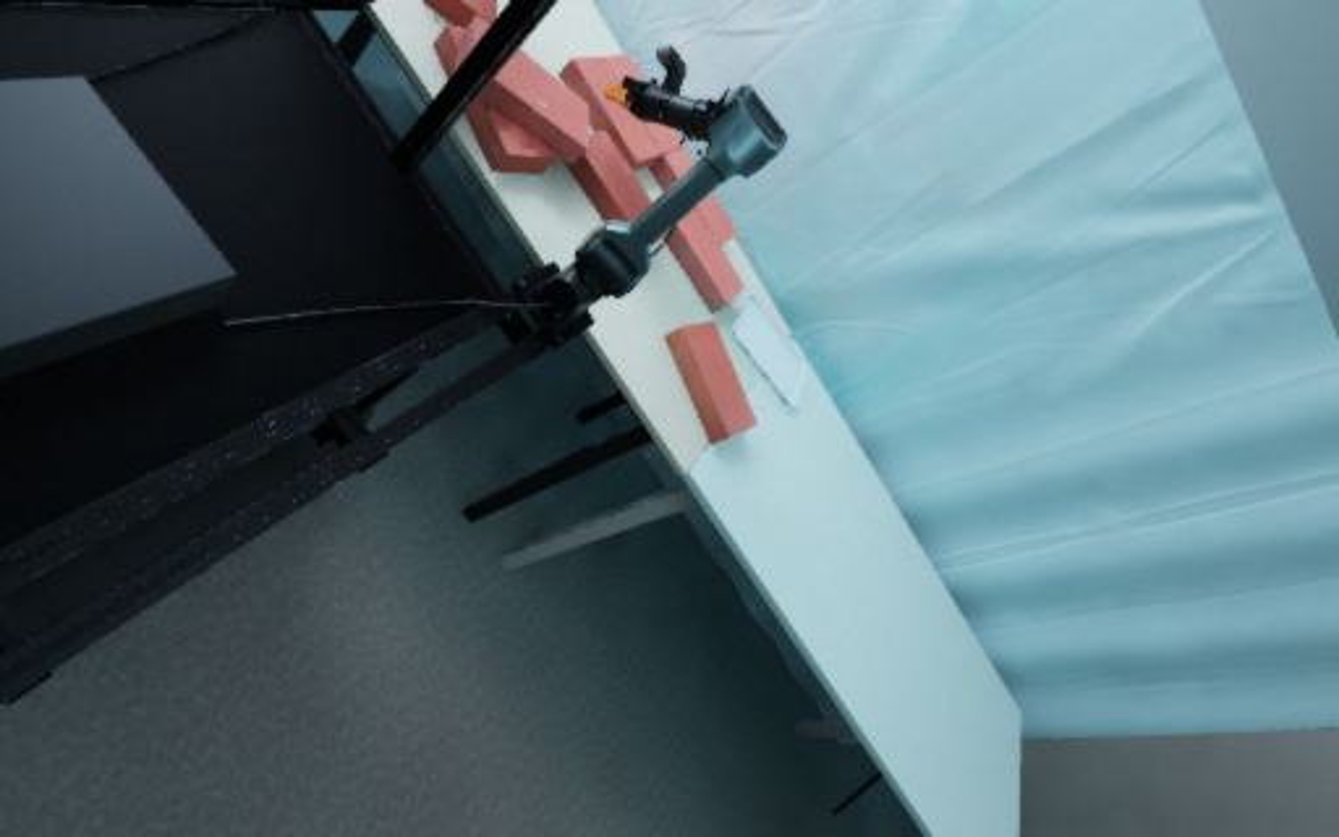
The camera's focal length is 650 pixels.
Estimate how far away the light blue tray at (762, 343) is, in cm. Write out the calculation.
Real size: about 26.2 cm
Edge pixels: (740, 310), (801, 392)
Size in the image = sqrt((801 - 740)^2 + (392 - 310)^2) = 102 px
Depth = focal length * real size / size in the image = 650 * 26.2 / 102 = 167.0 cm
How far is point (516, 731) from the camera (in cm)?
158.5
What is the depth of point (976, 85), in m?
1.333
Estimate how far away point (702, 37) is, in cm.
152.4
